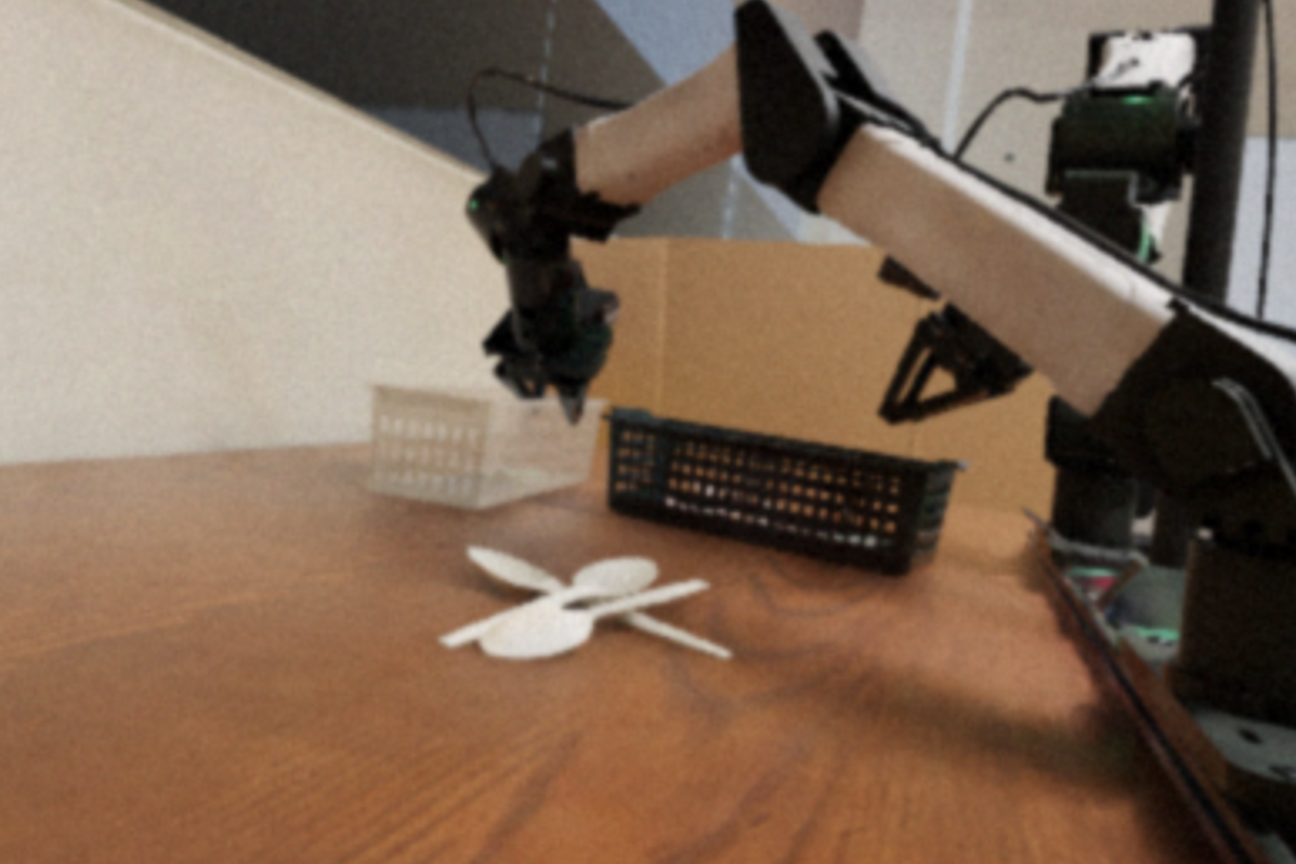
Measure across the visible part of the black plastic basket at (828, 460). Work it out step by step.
Actual size: about 9.2 cm
Edge pixels: (767, 549), (785, 439)
Apparent size = sqrt((785 - 767)^2 + (549 - 439)^2) = 111 px
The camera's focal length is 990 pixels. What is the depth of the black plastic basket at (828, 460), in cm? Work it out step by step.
Distance from the camera = focal length * actual size / apparent size = 990 * 9.2 / 111 = 82.1 cm
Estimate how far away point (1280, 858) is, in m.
0.278
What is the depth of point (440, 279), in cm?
134.4
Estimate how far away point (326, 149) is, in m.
1.071
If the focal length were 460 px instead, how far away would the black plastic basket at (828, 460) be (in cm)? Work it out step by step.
Distance from the camera = focal length * actual size / apparent size = 460 * 9.2 / 111 = 38.1 cm
